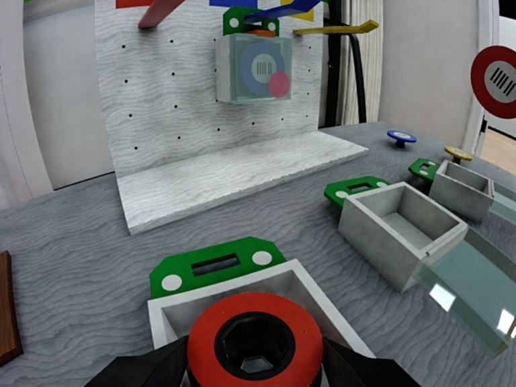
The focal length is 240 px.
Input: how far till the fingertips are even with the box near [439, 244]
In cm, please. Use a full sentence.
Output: In the pointing direction, the distance still to close between the jaws and the box near [439, 244] is 3.6 cm.
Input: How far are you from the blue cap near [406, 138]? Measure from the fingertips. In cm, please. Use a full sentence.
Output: The blue cap near [406, 138] lies roughly 42.0 cm from the fingertips.
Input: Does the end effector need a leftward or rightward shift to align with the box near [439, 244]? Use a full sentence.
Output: Horizontally, the box near [439, 244] is offset from the gripper to the right.
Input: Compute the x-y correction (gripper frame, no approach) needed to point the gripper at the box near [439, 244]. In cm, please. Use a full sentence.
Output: To line the gripper up with the box near [439, 244] in its own frame, it should move 11.4 cm right and 2.8 cm up.
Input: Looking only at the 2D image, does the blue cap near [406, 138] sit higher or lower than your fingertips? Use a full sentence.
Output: The blue cap near [406, 138] is higher in the 2D image.
